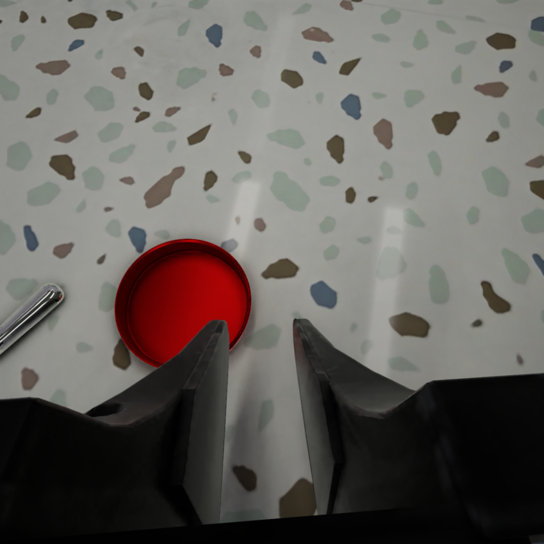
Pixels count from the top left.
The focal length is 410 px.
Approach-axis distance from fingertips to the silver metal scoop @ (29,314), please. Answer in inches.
Roughly 1.5 inches ahead of the tips.
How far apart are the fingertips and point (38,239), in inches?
5.8 inches away.
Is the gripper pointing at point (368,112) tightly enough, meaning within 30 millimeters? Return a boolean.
False
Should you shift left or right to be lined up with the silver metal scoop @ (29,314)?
The silver metal scoop @ (29,314)? left.
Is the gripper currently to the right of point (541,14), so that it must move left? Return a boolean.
False
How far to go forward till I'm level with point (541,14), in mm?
Still 216 millimeters.
